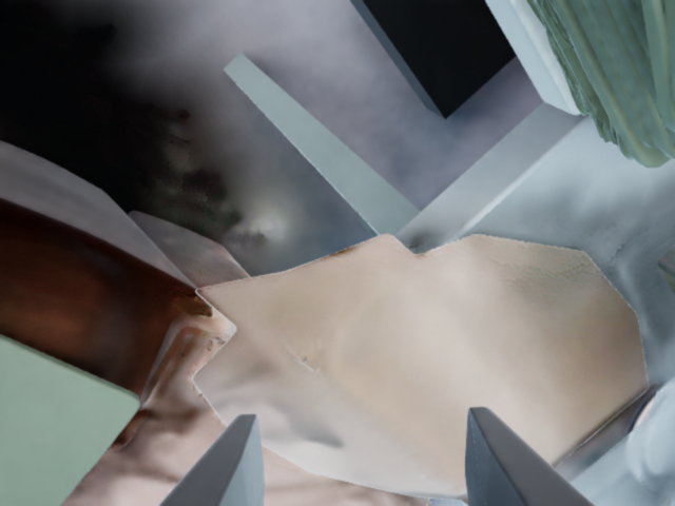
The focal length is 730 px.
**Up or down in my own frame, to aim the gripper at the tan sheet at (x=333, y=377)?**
You'd move down.

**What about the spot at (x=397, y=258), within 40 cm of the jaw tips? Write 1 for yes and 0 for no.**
1

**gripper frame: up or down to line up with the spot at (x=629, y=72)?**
To aim directly at the spot at (x=629, y=72), the end effector must shift, in its own frame, up.

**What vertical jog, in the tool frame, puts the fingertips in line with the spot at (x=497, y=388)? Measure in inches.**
Move the gripper 8.6 in down.

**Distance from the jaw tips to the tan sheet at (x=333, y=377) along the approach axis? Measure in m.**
0.244 m forward.

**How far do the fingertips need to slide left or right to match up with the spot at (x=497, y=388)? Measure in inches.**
Approximately 3.9 in to the right.

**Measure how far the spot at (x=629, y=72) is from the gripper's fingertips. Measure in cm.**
About 21.3 cm straight-line.

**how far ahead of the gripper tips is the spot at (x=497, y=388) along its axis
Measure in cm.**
28.0 cm or so.

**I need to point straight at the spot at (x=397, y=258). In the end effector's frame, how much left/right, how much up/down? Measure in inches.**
It's 1.2 in to the right and 4.4 in down in the gripper's frame.

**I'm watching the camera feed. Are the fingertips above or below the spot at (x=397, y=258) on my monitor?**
The fingertips appear below the spot at (x=397, y=258) in the frame.

